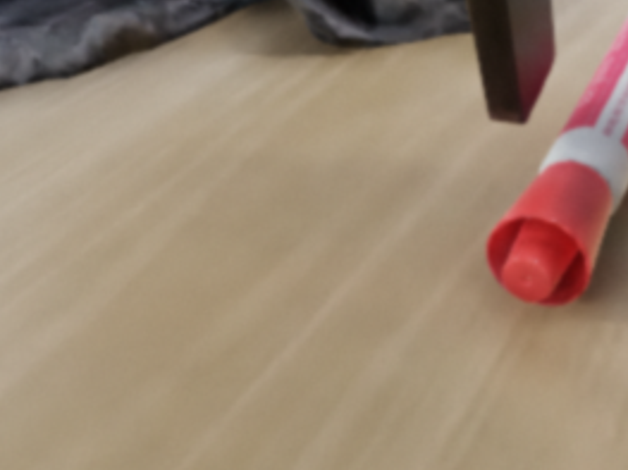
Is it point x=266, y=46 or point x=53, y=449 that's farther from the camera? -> point x=266, y=46
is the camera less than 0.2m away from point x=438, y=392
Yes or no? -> yes
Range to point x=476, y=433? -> around 0.114m
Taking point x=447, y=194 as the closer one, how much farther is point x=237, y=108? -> around 0.052m
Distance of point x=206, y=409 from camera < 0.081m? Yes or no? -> no
